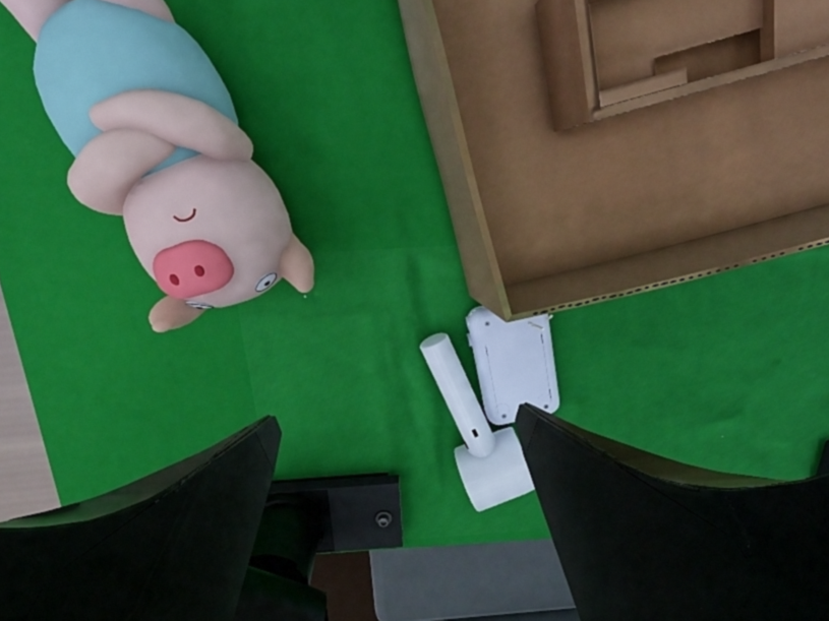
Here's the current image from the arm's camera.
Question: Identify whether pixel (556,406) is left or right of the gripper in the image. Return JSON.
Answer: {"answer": "right"}

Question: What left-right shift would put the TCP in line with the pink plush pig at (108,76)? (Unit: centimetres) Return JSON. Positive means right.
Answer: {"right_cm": -13.8}

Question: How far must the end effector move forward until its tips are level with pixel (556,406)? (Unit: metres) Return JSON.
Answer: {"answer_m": 0.116}

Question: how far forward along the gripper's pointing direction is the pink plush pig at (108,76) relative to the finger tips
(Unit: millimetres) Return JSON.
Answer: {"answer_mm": 143}

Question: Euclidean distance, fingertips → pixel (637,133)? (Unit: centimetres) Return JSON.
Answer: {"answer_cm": 27.7}

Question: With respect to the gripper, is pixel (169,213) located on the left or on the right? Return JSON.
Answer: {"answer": "left"}

